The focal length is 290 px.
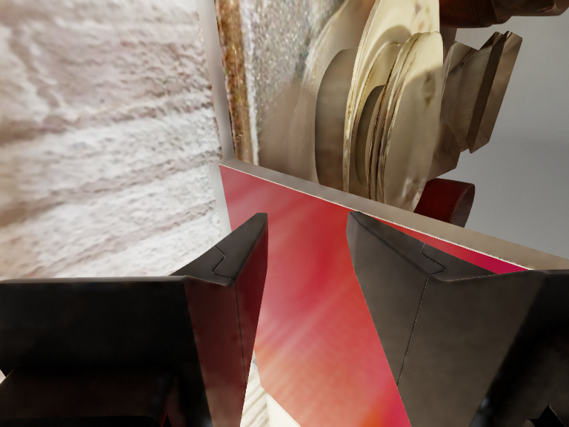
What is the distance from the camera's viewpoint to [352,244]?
0.338 ft

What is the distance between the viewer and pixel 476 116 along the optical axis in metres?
0.385

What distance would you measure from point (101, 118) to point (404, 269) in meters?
0.256

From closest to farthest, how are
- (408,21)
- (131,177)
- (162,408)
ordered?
(162,408), (131,177), (408,21)

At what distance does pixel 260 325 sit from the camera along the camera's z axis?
0.360 meters

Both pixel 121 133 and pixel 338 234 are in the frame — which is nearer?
pixel 338 234

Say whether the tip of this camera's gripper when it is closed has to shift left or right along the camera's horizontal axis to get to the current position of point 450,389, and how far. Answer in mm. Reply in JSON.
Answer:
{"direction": "right", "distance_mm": 23}

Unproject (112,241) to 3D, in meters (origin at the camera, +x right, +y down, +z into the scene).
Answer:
(-0.160, 0.026, 0.267)

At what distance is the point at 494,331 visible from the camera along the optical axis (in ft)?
0.145

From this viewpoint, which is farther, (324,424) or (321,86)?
(324,424)

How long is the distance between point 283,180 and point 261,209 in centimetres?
3.9

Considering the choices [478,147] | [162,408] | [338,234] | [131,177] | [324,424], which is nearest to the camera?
[162,408]

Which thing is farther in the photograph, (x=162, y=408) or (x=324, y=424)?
(x=324, y=424)

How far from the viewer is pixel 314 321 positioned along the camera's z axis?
26.7cm

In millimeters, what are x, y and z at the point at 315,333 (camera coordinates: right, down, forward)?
(30, 114, 274)

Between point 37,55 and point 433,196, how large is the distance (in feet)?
1.507

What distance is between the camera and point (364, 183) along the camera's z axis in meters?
0.344

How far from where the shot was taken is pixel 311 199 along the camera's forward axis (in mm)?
203

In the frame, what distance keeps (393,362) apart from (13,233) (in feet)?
0.884

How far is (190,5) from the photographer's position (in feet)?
0.830

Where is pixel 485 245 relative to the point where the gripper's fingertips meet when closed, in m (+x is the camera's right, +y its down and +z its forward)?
(0.090, 0.011, 0.029)

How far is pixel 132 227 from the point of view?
277mm

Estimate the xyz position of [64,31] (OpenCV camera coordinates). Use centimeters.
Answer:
(-15.3, -12.7, 19.9)

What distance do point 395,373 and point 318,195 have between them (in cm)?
13.5

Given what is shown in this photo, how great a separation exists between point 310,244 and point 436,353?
0.546ft

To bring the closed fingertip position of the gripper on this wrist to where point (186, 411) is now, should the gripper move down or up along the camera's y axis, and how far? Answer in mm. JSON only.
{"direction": "down", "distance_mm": 28}

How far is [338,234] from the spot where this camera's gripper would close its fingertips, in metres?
0.092
